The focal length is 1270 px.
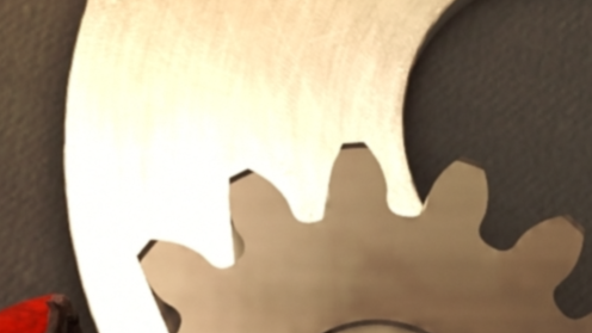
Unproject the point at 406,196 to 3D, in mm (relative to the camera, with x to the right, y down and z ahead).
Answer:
(14, 4, 160)

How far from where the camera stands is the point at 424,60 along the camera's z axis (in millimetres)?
174

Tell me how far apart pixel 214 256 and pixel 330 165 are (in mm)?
19

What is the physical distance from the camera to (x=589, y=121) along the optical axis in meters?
0.172

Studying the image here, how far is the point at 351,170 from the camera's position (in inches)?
3.66

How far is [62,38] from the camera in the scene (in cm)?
17.3

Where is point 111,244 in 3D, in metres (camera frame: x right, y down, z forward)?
(-0.023, 0.010, 0.156)

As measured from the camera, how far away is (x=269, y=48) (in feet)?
0.540

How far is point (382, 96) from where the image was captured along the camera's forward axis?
0.163m

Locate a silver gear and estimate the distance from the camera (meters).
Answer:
[446,326], 0.090 meters

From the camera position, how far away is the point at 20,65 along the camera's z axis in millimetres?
171

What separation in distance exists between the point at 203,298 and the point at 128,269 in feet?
0.221

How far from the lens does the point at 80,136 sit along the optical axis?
0.160m
